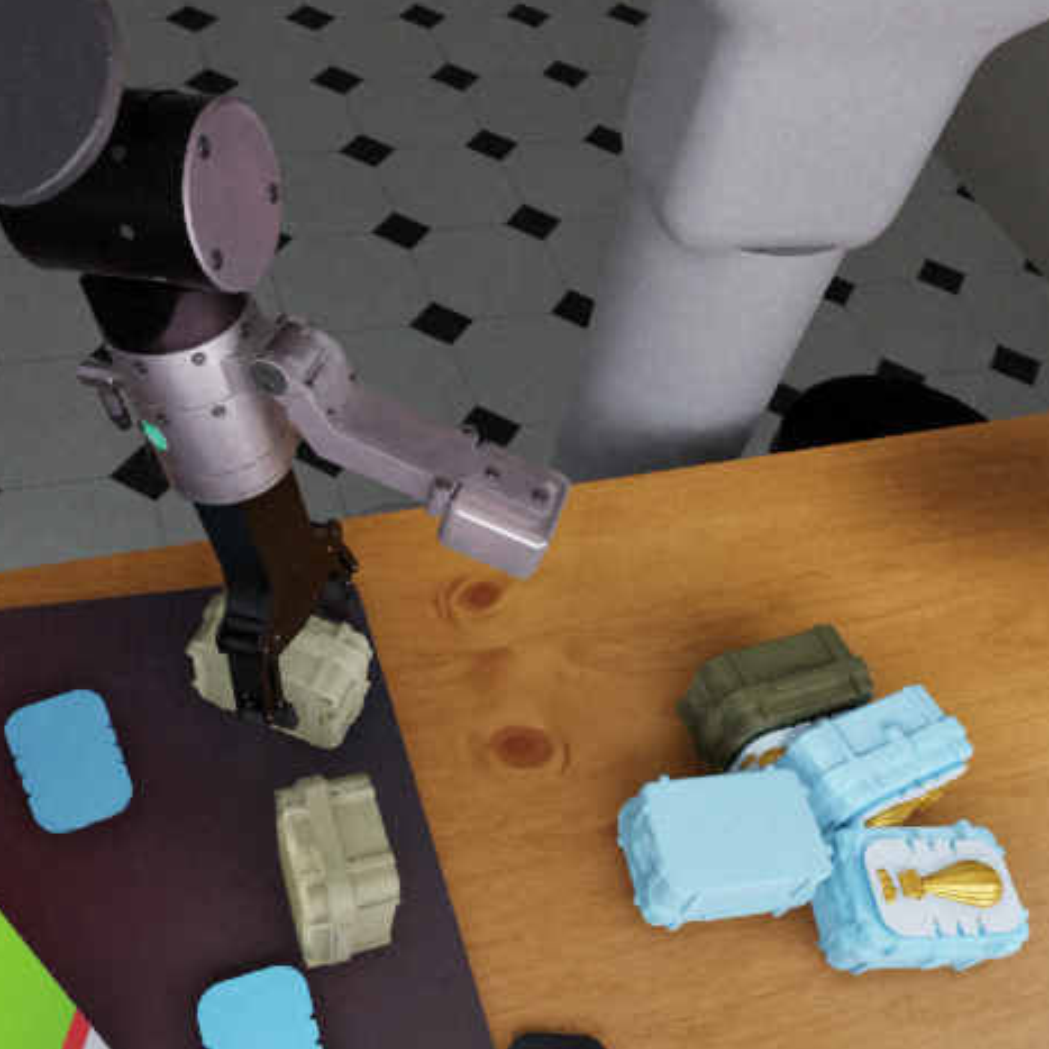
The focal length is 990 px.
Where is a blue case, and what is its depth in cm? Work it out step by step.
Location: (713, 865)
Edges: (626, 857), (819, 833)
Size in pixels = √((819 − 626)² + (857 − 833)²) = 194 px
Real size ≈ 10.1 cm
Distance from the camera = focal length × real size ÷ size in pixels = 990 × 10.1 ÷ 194 = 51.5 cm
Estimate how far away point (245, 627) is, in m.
0.466
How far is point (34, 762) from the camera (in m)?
0.523
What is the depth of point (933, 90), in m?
0.605
